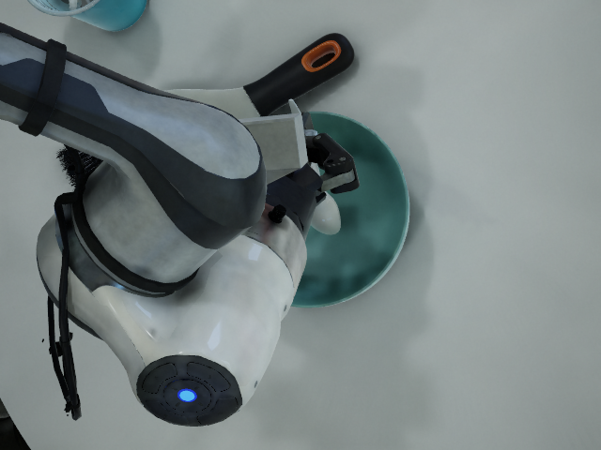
Estimate the distance that separates the spot at pixel (54,7) and the spot at pixel (577,28). In metres, please.
0.46m
Between the spot at pixel (269,47) and the spot at pixel (554,339), how far is it? In metres, please.
0.37m
How much farther from the viewer is the spot at pixel (588,407) than the spot at pixel (100,107)? In metres, please.
0.37m
distance camera the spot at pixel (577,28)
In metres, please.
1.48m
If I'm looking through this camera, how far away is the spot at pixel (554,339)? In metres, please.
1.45m
At what distance from the camera does the spot at pixel (269,47) appear? In metres, please.
1.56m
Compute the depth of the spot at pixel (54,7) in camera coordinates. In metres, please.
1.53m
what is distance of the spot at pixel (319,248) to the camera
In metres, please.
1.52m
